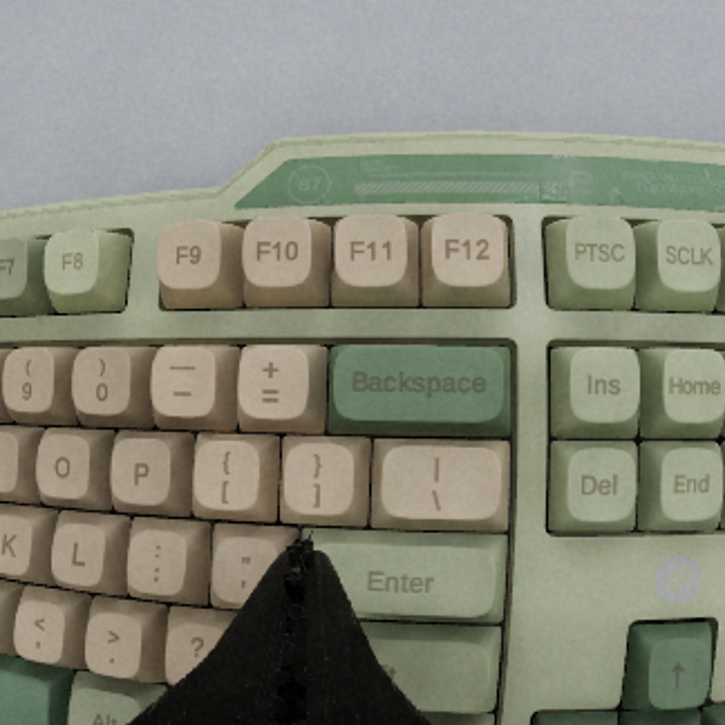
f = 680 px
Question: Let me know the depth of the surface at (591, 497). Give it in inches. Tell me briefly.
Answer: Maybe 4.9 inches.

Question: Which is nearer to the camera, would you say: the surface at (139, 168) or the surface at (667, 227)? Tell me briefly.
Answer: The surface at (667, 227), by the look of it.

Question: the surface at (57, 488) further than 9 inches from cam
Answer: Nope.

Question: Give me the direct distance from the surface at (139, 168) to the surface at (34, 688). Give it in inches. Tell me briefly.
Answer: That's roughly 5.8 inches.

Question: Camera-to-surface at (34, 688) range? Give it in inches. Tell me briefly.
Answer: 5.1 inches.

